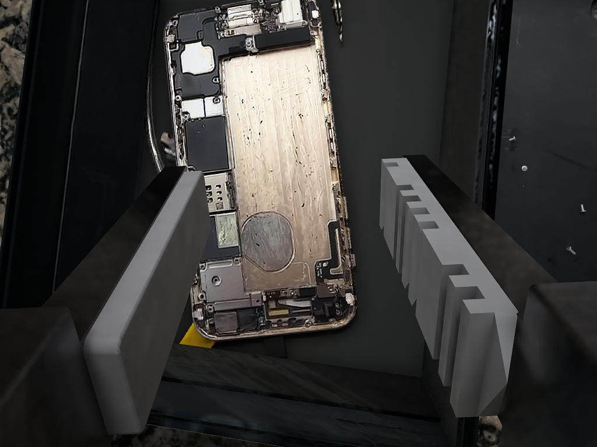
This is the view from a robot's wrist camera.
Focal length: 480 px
The distance separating the spot at 0,155 and the cable near 149,122 is roughly 77 mm.
As the crow flies, the spot at 476,83 to the spot at 197,11 is 125 mm.
Comparing the spot at 284,343 with the spot at 571,376, the nearer to the camera is the spot at 571,376.
Taking depth into account, the spot at 234,379 and the spot at 284,343 are 40 mm apart.
Relative to the camera, the cable near 149,122 sits at a depth of 205 mm.
When the spot at 0,155 and the spot at 476,83 are compared by camera distance, the farther is the spot at 0,155.
Between the spot at 197,11 and the spot at 312,387, the nearer to the camera turns out to be the spot at 312,387.
